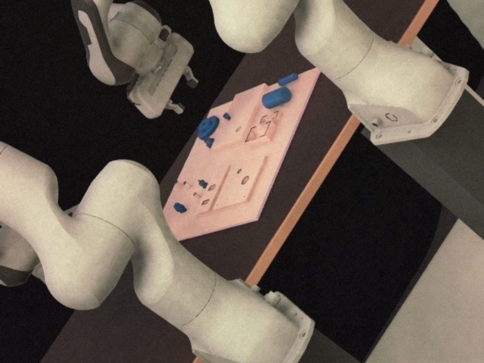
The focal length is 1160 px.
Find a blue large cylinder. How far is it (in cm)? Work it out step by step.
Position in the image: (271, 101)
Edge pixels: (262, 103), (290, 92)
Size in pixels = √((290 − 262)² + (103 − 92)²) = 30 px
Actual size ≈ 6.5 cm
Depth = focal length × actual size ÷ size in pixels = 1160 × 6.5 ÷ 30 = 251.3 cm
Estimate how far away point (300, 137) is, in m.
2.28
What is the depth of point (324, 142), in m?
2.19
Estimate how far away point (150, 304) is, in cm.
185.2
